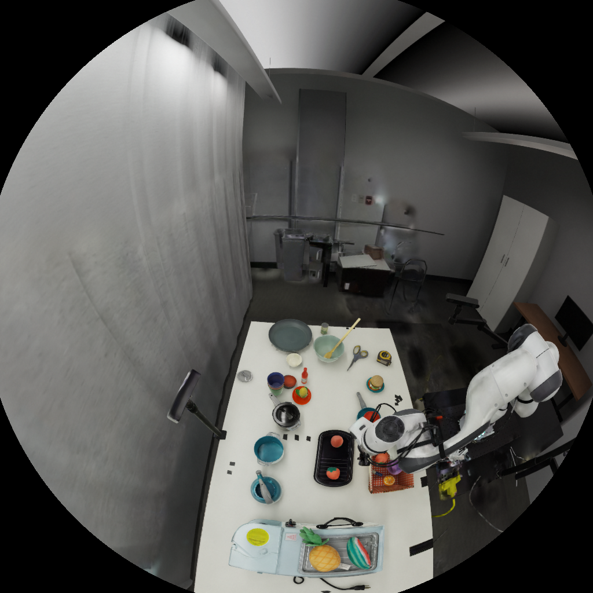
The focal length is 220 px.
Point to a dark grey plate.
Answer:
(296,340)

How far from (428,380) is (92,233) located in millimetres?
2606

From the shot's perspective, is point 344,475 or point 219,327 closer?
point 344,475

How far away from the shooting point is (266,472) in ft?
2.160

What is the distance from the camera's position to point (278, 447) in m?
0.751

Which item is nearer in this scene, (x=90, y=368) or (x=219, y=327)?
(x=90, y=368)

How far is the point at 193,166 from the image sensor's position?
37.33 inches

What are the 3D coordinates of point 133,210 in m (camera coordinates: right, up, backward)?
(-0.584, 0.308, -0.576)

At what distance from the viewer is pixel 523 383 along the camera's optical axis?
244 mm

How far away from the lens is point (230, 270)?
1834 millimetres

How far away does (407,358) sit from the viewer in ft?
6.734

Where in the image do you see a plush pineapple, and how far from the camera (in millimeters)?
(306, 535), 327 millimeters

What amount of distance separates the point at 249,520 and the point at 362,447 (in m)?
0.544

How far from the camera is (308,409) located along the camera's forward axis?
0.906 m

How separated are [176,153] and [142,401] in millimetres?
1092

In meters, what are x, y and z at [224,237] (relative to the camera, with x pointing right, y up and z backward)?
(-0.567, 0.466, -1.606)

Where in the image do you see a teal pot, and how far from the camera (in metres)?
(270, 446), 0.753 metres

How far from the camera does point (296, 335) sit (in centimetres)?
128.3

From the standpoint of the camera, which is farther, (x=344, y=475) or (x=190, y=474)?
(x=190, y=474)

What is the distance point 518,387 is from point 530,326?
18.7 centimetres
